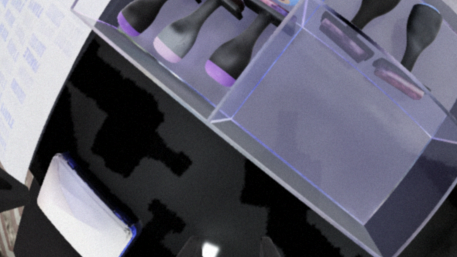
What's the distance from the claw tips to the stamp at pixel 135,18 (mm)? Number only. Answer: 150
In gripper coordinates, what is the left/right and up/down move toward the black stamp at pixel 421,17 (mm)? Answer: right 114 and up 84
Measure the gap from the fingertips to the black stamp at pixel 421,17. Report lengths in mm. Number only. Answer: 165
